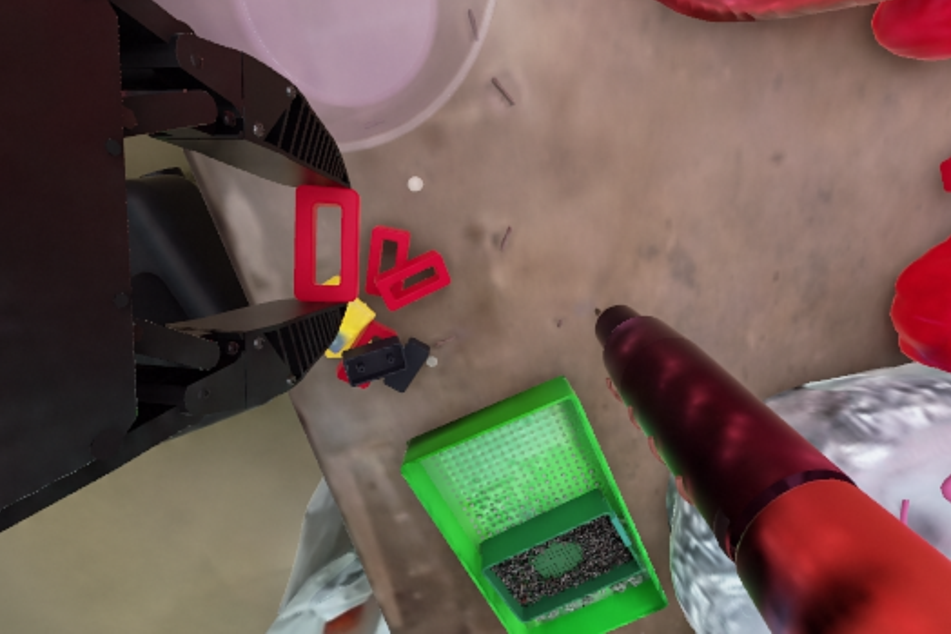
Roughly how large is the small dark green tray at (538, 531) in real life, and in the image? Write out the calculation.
Physical size ≈ 12.1 cm
Opposite edges: (492, 588), (622, 528)
Size in pixels = sqrt((622 - 492)^2 + (588 - 528)^2) = 143 px
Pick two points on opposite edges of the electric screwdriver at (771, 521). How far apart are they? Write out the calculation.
Physical size ≈ 3.3 cm
Opposite edges: (735, 565), (826, 457)
Size in pixels = sqrt((826 - 735)^2 + (565 - 457)^2) = 141 px
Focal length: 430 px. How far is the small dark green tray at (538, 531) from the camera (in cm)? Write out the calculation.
Depth = focal length * physical size / size in pixels = 430 * 12.1 / 143 = 36.4 cm
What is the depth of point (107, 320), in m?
0.070
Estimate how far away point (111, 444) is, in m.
0.071
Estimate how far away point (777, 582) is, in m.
0.087
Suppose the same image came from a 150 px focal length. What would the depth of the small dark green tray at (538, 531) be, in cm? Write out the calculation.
Depth = focal length * physical size / size in pixels = 150 * 12.1 / 143 = 12.7 cm
